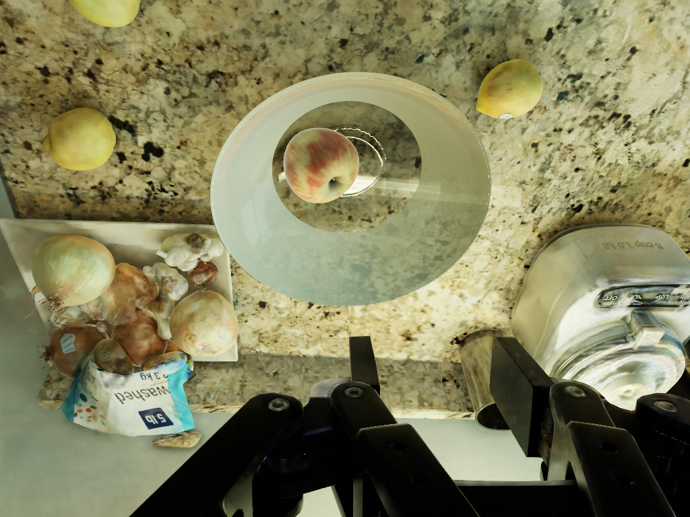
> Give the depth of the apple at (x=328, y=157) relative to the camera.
499 mm
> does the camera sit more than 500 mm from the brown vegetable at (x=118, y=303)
yes
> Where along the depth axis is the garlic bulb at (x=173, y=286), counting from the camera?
636 mm
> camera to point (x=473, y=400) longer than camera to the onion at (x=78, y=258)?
yes
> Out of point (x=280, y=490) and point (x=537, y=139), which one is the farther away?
point (x=537, y=139)
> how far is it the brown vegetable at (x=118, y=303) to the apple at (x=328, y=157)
354 mm
